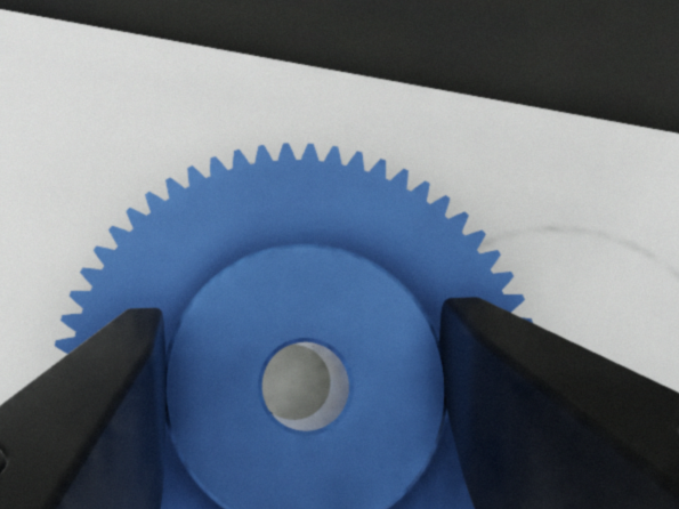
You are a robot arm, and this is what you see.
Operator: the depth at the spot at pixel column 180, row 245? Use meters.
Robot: 0.119 meters
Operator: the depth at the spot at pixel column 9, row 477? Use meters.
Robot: 0.065 meters
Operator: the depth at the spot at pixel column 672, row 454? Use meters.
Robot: 0.070 meters
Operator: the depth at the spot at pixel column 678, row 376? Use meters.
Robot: 0.162 meters
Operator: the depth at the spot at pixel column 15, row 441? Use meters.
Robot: 0.071 meters
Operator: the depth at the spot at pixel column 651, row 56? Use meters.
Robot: 0.175 meters
